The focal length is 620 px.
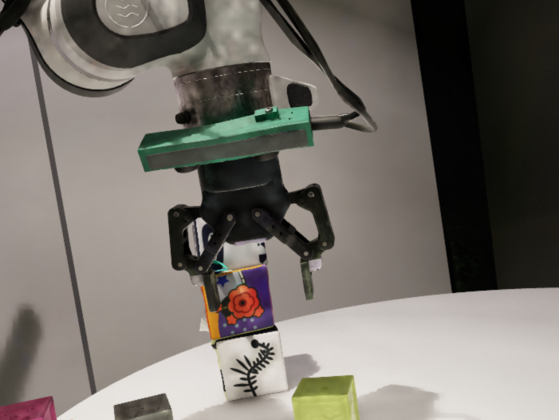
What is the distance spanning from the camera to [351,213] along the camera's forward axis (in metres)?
1.626

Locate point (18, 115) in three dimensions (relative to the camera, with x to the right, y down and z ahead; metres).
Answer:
(-0.606, -0.219, 1.438)

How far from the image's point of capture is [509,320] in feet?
2.964

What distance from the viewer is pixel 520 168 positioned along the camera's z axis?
152.8cm

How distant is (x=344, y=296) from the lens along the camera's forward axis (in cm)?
162.6

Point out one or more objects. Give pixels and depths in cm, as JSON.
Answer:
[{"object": "grey cube", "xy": [145, 419], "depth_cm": 58.4}, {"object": "yellow green cube", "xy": [330, 399], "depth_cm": 56.6}]

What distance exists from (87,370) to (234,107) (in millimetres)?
1163

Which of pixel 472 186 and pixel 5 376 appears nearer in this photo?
pixel 5 376

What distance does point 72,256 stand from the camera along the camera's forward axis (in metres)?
1.472

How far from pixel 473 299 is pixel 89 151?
3.067ft

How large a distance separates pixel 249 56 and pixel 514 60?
1.156 m

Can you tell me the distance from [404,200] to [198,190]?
55.2 cm

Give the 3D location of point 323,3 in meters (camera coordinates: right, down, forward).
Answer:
(0.112, -0.528, 1.596)

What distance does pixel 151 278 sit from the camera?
1513mm

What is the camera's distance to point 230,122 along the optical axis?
47.6 centimetres

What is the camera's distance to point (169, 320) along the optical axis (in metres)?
1.525

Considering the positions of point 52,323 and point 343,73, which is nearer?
point 52,323

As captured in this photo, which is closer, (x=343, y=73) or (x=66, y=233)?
(x=66, y=233)
